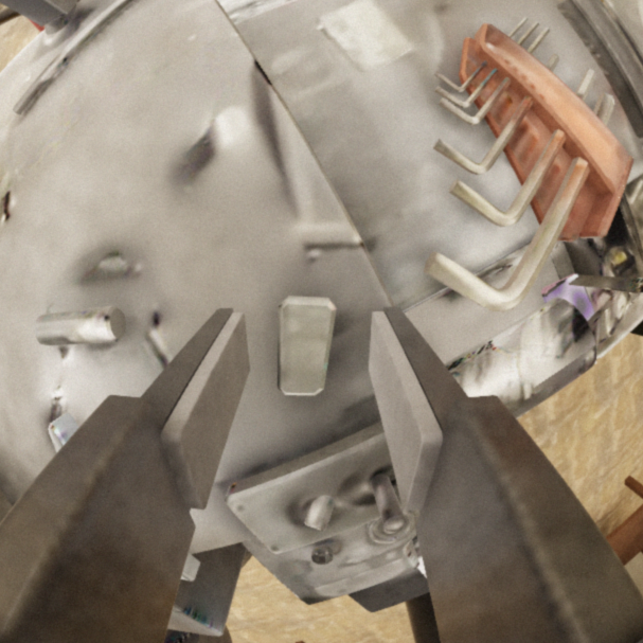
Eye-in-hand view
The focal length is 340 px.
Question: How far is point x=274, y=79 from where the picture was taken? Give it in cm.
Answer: Approximately 13.0cm.

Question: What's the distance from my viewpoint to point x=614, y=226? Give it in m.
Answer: Approximately 0.261m.

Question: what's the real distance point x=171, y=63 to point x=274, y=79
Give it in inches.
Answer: Approximately 2.1in.

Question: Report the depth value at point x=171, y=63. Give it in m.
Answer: Approximately 0.091m.

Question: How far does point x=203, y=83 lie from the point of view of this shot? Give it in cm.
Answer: Approximately 9.3cm.

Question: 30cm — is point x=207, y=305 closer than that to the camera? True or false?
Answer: True.

